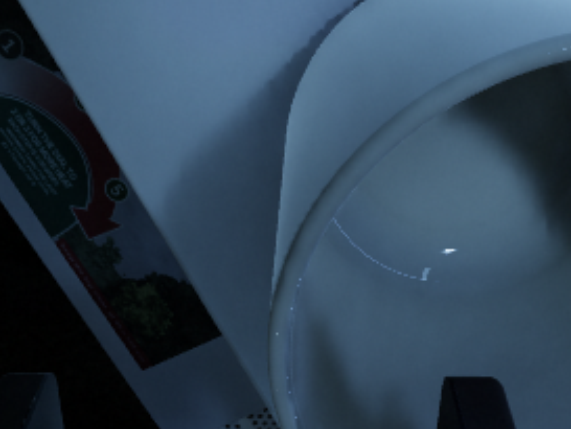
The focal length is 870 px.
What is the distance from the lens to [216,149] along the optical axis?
215 mm

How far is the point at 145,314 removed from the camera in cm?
42.3

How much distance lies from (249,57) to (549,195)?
0.080m

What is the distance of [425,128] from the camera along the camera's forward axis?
206 mm

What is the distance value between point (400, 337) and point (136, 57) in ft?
0.290

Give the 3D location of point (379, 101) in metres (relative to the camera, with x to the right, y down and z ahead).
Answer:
(0.013, -0.015, 0.118)

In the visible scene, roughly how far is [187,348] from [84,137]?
0.117 m

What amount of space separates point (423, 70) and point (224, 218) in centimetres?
11.3

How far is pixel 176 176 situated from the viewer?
21.7 centimetres

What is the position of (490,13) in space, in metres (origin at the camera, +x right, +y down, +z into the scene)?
(0.029, -0.029, 0.127)

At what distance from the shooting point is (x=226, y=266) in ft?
0.748

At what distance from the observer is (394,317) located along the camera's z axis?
19.8 cm

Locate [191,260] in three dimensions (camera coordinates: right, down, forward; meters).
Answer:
(-0.025, 0.012, 0.227)

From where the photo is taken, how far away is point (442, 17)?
13.7 centimetres

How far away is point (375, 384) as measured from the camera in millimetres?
170

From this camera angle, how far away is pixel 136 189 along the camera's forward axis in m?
0.219
